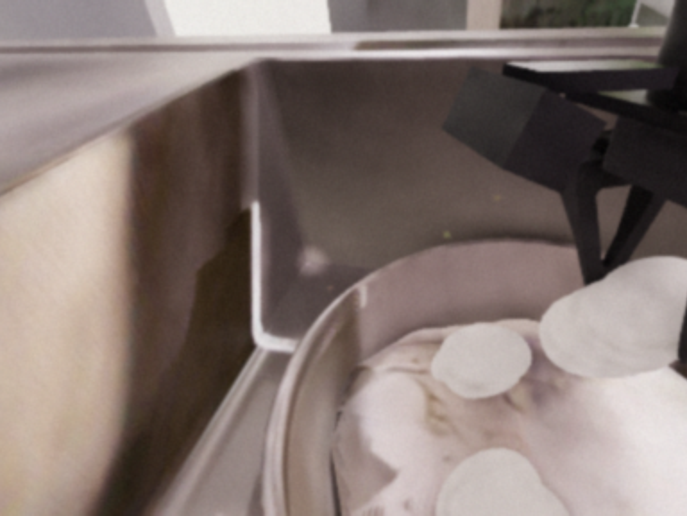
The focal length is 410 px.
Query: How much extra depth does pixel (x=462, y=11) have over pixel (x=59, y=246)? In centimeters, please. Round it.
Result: 43 cm
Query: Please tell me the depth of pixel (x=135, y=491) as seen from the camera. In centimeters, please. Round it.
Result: 27 cm
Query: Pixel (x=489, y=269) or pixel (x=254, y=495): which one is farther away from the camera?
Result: pixel (x=489, y=269)
